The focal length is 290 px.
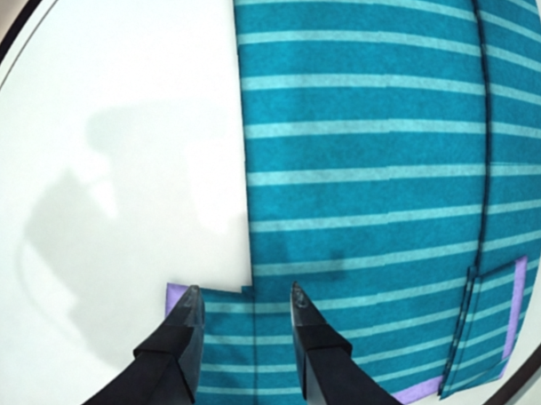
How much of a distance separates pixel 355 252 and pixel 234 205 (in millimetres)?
74

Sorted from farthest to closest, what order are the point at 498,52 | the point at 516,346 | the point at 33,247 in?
the point at 516,346 > the point at 33,247 > the point at 498,52

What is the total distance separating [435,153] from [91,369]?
0.986 feet

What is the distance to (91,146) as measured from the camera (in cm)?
14.9

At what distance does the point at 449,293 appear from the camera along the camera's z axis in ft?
0.567

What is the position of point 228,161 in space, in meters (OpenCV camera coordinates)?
(-0.022, -0.022, 0.154)

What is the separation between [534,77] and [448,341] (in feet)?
0.696

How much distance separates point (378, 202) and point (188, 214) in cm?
10.7

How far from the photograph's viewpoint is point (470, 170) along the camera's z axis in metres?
0.156

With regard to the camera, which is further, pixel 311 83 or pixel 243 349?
pixel 243 349

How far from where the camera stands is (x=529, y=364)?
33.9 cm

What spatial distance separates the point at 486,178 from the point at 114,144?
23.4cm

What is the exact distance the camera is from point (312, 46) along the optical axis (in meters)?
0.139

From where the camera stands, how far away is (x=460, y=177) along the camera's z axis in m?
0.156

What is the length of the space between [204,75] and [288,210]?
87mm

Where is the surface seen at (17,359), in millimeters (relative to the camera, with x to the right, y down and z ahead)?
(-252, 162, 184)

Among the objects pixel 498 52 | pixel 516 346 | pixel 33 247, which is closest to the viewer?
pixel 498 52

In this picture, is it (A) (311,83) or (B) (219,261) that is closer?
(A) (311,83)

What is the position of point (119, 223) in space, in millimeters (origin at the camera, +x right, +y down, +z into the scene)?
(-91, 13, 159)

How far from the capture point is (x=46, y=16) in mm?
128

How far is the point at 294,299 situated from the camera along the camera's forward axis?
95mm

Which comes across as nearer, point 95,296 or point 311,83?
point 311,83

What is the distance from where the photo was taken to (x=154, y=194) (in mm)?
157
